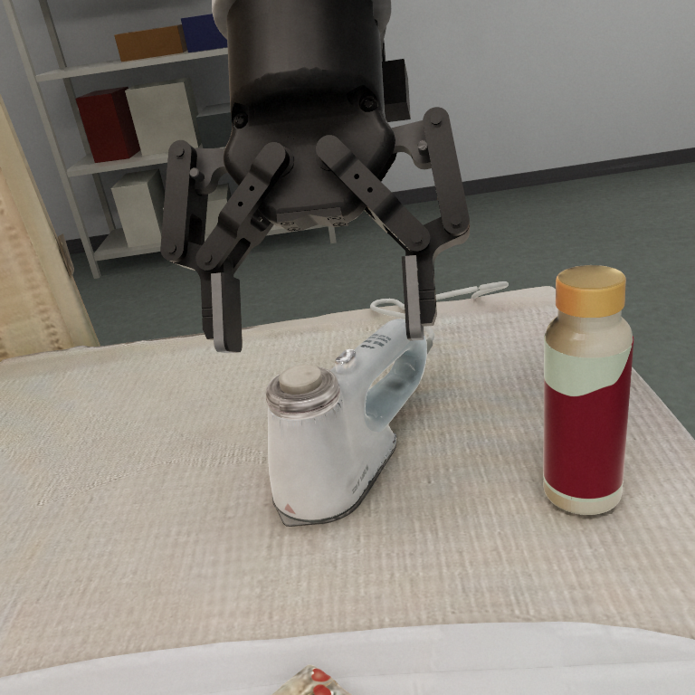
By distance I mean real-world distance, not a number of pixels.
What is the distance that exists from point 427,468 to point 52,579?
28.9cm

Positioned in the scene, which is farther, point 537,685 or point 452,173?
point 537,685

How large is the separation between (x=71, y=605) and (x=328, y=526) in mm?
183

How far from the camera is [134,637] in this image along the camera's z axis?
16.66 inches

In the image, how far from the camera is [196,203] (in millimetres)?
334

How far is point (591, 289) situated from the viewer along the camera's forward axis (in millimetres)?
392

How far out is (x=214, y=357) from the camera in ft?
2.462

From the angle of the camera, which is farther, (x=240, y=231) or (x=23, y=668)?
(x=23, y=668)

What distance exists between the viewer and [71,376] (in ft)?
2.481

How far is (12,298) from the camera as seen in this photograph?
0.833m

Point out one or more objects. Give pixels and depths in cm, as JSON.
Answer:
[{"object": "red bottle", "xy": [594, 442], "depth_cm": 43.2}, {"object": "white garment steamer", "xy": [318, 453], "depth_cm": 47.1}, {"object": "white power cord", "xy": [470, 290], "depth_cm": 68.8}]

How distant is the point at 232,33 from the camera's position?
0.311m

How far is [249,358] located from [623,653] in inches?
18.85

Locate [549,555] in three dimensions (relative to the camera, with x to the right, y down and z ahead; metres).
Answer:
(0.133, 0.137, 0.438)

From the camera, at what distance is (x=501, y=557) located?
44.2 centimetres

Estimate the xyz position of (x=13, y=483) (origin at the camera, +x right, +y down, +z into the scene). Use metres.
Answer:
(-0.294, 0.120, 0.587)

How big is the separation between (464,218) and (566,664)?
25.1 cm

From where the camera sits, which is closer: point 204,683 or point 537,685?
point 537,685
